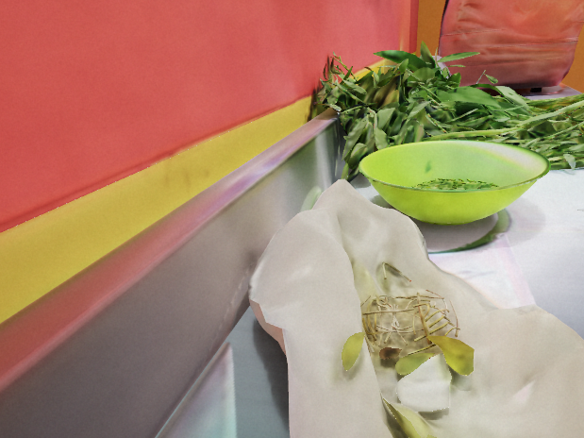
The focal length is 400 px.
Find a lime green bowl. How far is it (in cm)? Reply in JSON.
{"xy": [510, 163], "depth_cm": 42.8}
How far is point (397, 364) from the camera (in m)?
0.228
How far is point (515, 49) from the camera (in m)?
1.023
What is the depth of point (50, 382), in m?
0.149
